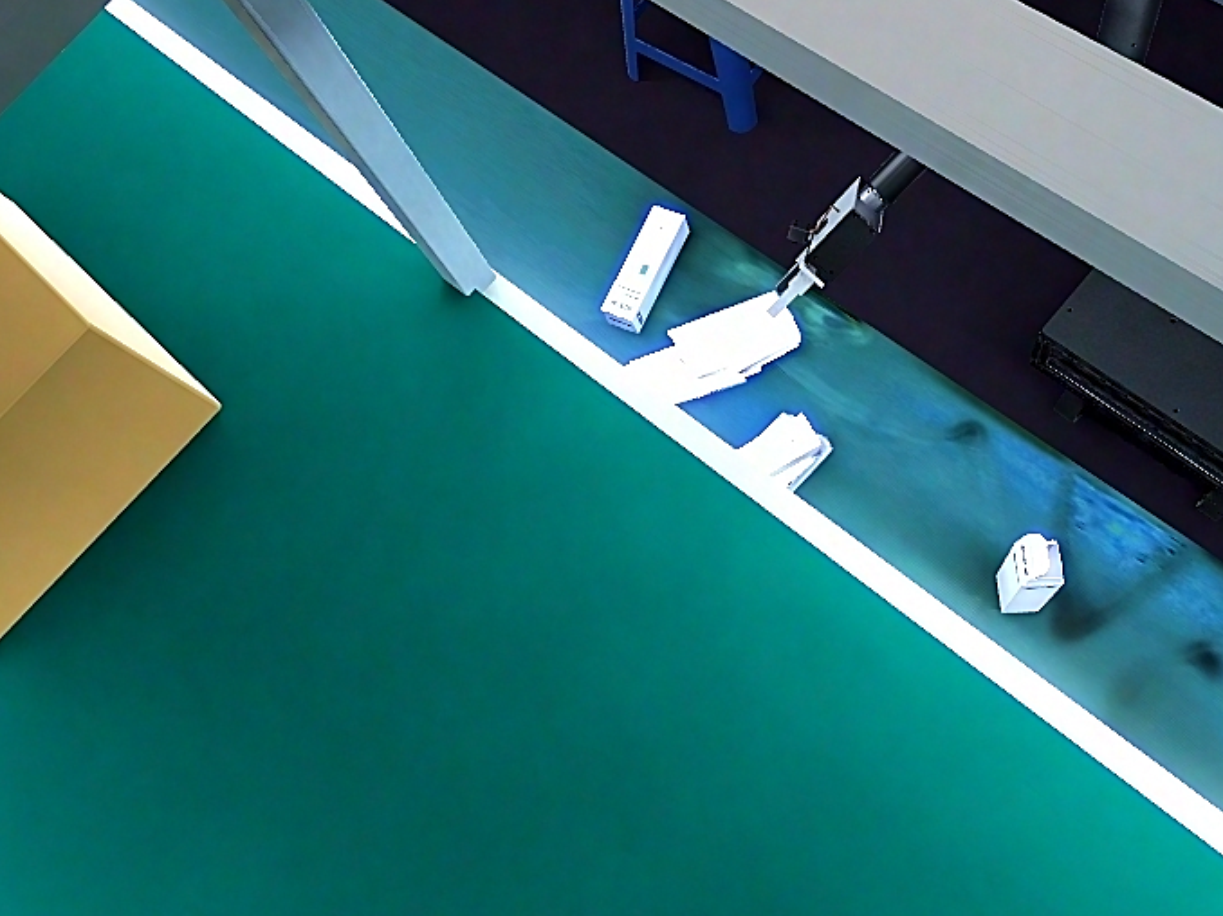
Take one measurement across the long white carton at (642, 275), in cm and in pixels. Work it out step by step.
Physical size ≈ 18.2 cm
Edge pixels: (617, 326), (674, 212)
Apparent size = √((674 − 617)² + (326 − 212)²) = 127 px
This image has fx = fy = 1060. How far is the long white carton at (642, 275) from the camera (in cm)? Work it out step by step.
Distance = focal length × physical size / apparent size = 1060 × 18.2 / 127 = 151.9 cm
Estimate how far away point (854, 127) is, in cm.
239.8
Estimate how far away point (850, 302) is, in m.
2.286
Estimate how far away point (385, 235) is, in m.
1.121
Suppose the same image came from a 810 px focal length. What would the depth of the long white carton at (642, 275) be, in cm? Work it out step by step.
Distance = focal length × physical size / apparent size = 810 × 18.2 / 127 = 116.1 cm
